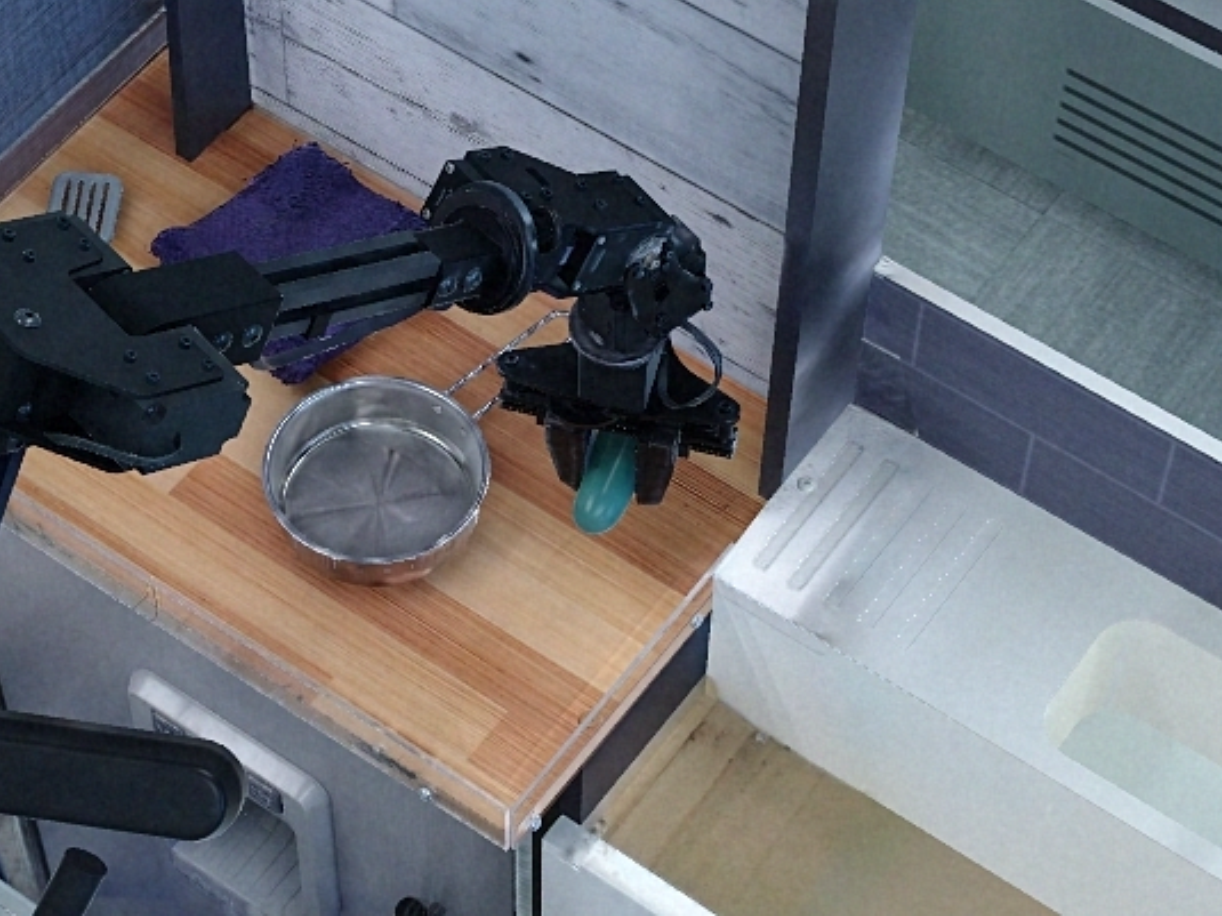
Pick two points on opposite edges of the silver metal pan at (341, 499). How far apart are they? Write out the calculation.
Physical size ~ 8.1 cm
Edges: (408, 379), (463, 547)
Size in the image = sqrt((463 - 408)**2 + (547 - 379)**2) = 177 px
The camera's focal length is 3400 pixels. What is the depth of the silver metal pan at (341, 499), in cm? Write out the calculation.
Distance from the camera = focal length * physical size / size in the image = 3400 * 8.1 / 177 = 155.6 cm
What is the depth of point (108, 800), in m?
0.992
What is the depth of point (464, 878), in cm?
151.9
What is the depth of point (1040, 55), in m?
2.126
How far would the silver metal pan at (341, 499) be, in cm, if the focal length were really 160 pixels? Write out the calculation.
Distance from the camera = focal length * physical size / size in the image = 160 * 8.1 / 177 = 7.3 cm
